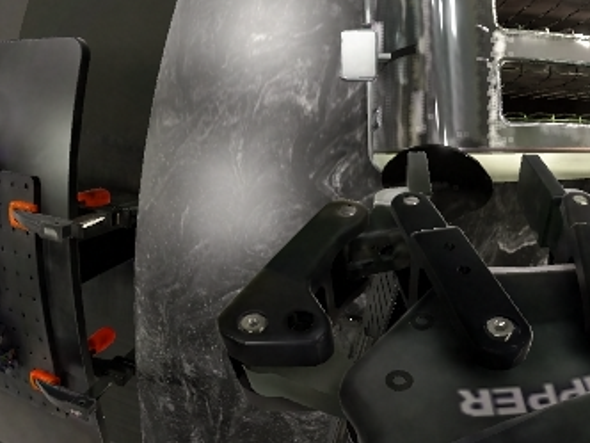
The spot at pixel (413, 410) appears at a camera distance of 2.5 inches.
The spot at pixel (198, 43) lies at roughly 14.5 inches from the camera.
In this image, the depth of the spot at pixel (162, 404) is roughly 17.6 inches.
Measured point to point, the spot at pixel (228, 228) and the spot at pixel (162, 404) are 9.4 inches apart.
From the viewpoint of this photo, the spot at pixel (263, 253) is 15.5 inches away.
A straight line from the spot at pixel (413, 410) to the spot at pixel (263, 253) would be 13.2 inches long.
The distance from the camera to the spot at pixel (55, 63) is 15.1 inches.
